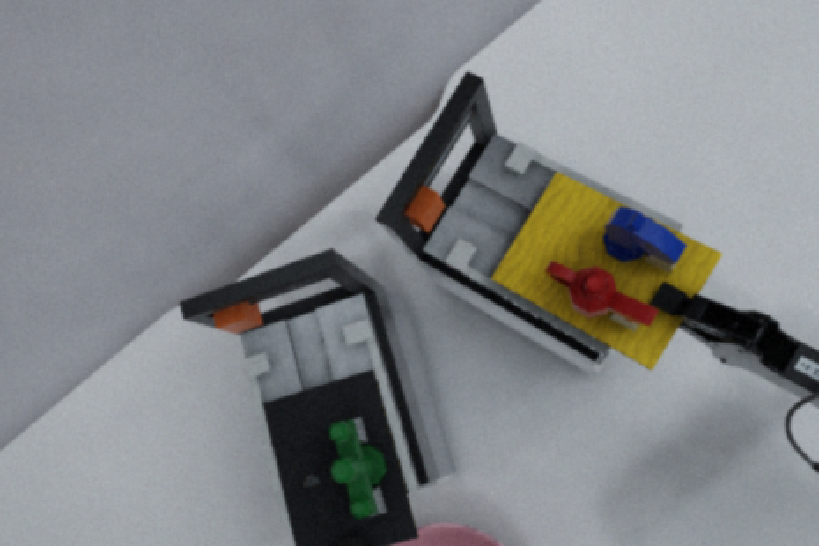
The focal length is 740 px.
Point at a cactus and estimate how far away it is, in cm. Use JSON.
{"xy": [358, 464], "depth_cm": 52.6}
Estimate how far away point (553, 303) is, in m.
0.55
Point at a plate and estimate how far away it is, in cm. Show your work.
Location: (302, 416)
Endpoints: (282, 482), (396, 453)
Span in the image = √((396 − 282)² + (482 − 453)²) = 118 px
True span ≈ 9.5 cm
Distance = focal length × true span ÷ span in the image = 740 × 9.5 ÷ 118 = 59.6 cm
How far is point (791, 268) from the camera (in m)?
0.68
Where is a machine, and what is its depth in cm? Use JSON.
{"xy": [376, 333], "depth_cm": 60.5}
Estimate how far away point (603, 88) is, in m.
0.76
